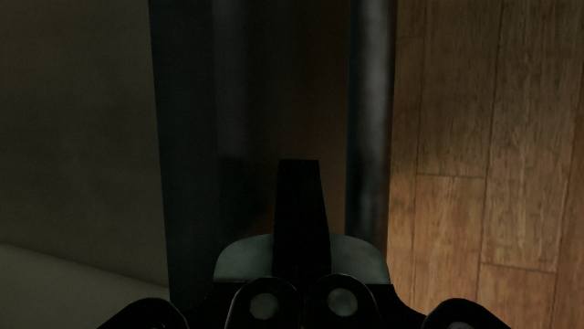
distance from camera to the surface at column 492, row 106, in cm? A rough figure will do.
67

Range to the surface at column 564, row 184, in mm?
638

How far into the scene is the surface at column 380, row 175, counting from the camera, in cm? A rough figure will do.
10

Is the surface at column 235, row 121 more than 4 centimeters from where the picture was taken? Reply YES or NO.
YES

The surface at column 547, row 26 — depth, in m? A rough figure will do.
0.61

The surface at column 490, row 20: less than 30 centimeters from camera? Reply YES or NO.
NO

